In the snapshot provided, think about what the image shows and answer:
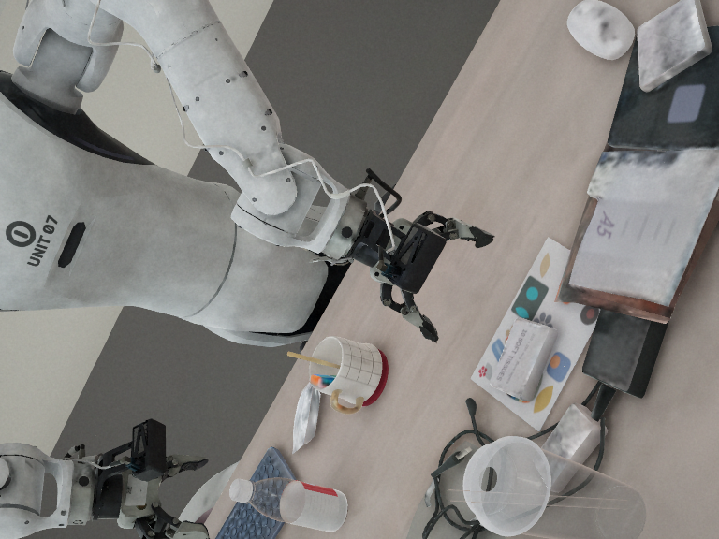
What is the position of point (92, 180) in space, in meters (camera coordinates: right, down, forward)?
(-0.357, -0.119, 1.341)

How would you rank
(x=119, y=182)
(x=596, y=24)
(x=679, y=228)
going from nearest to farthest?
(x=679, y=228) → (x=596, y=24) → (x=119, y=182)

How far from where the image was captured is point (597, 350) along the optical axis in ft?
3.636

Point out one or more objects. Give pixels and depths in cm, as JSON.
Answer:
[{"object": "white computer mouse", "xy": [612, 42], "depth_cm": 124.7}, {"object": "black power adapter", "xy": [627, 367], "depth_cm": 106.9}, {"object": "white mug", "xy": [350, 381], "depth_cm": 139.3}]

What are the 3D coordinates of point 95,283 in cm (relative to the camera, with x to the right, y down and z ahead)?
(-37.4, 1.9, 142.6)

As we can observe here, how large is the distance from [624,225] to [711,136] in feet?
0.440

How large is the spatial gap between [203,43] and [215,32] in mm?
22

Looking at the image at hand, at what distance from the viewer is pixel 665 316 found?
1027 mm

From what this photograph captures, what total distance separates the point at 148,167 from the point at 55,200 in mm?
195

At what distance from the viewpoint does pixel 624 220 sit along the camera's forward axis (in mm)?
1140

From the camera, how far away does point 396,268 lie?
41.53 inches

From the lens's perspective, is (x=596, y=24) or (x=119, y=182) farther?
(x=119, y=182)

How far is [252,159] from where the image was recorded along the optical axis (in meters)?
1.078

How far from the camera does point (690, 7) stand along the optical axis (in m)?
1.165

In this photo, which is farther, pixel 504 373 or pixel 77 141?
pixel 77 141

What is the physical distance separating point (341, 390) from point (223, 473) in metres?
0.492

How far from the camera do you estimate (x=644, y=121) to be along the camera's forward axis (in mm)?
1180

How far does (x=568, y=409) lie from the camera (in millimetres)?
1120
